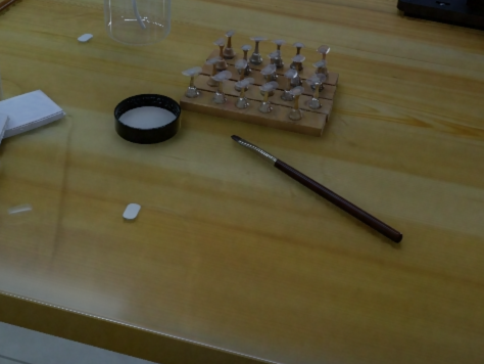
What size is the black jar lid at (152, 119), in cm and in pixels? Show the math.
Real size ≈ 4.7 cm
Edges: (114, 119), (180, 119)
Apparent size = 180 - 114 = 66 px
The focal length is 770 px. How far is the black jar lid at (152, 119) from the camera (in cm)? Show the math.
Depth = focal length · real size / apparent size = 770 · 4.7 / 66 = 54.8 cm
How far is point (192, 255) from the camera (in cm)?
46.7
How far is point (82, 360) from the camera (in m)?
1.30
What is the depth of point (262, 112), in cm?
58.8
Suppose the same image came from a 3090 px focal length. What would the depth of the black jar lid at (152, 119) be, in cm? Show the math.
Depth = focal length · real size / apparent size = 3090 · 4.7 / 66 = 220.0 cm
